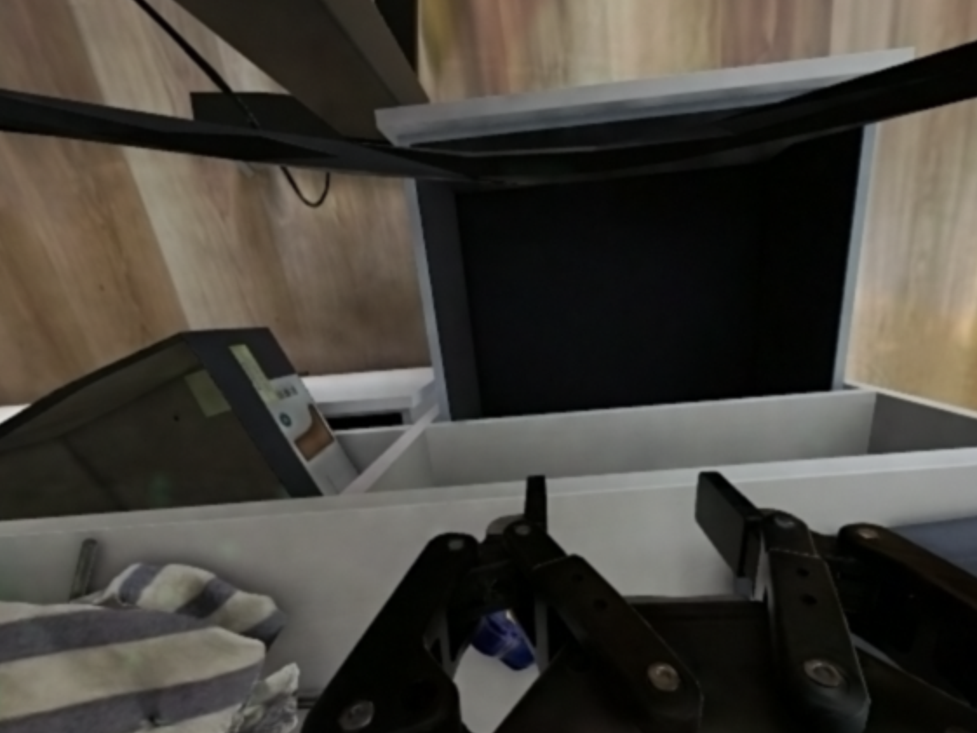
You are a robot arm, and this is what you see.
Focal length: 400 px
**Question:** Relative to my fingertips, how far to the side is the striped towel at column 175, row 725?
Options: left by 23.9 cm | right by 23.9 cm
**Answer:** left by 23.9 cm

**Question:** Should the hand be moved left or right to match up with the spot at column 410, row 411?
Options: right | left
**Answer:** left

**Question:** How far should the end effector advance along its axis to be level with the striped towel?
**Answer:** 1.7 cm

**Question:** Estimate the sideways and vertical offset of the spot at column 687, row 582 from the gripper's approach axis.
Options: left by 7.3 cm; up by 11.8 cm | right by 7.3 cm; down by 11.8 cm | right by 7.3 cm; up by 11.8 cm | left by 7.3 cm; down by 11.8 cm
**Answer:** right by 7.3 cm; down by 11.8 cm

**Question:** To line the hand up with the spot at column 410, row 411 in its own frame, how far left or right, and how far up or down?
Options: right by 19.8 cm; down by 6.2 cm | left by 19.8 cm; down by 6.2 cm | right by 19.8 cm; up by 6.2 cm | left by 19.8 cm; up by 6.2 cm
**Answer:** left by 19.8 cm; down by 6.2 cm

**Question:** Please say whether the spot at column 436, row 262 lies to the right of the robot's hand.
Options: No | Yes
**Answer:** No

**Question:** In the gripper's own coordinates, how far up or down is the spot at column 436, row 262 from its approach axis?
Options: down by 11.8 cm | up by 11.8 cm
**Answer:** up by 11.8 cm

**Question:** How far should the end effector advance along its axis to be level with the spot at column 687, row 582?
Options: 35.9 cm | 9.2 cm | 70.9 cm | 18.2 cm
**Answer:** 9.2 cm

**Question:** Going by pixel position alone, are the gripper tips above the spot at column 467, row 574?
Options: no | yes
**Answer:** yes

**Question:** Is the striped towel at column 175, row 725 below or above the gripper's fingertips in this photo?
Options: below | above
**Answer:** below

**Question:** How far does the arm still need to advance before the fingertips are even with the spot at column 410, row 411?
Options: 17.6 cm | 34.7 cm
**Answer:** 34.7 cm

